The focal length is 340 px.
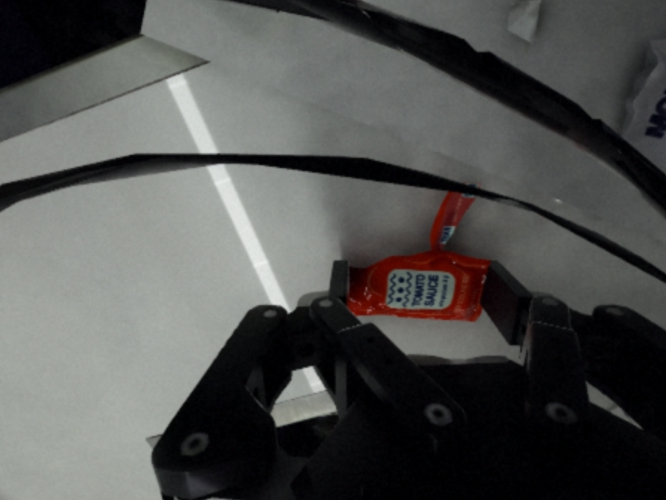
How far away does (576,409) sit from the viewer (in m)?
0.069

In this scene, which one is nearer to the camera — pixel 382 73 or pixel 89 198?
pixel 382 73

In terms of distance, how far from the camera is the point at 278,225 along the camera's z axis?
0.559 feet

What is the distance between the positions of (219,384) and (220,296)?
0.346 ft

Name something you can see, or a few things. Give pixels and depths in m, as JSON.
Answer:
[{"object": "small scrap", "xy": [519, 17], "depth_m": 0.128}, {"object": "red sachet", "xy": [408, 295], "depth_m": 0.161}]

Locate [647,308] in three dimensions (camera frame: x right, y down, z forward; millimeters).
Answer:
(175, 32, 181)

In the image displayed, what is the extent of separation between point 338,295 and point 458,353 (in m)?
0.106

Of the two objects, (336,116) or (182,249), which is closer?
(336,116)

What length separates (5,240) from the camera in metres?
0.178

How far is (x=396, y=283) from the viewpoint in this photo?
0.521 feet

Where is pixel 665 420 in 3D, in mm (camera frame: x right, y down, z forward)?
(95, 48, 93)

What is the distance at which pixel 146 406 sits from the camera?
21.7 centimetres

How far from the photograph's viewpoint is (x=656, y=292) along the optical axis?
0.177 metres

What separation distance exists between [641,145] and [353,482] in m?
0.179

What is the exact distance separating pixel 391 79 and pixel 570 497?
0.145 meters

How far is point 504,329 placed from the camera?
5.35 inches

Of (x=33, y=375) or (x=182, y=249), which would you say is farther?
(x=33, y=375)

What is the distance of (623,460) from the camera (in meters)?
0.066
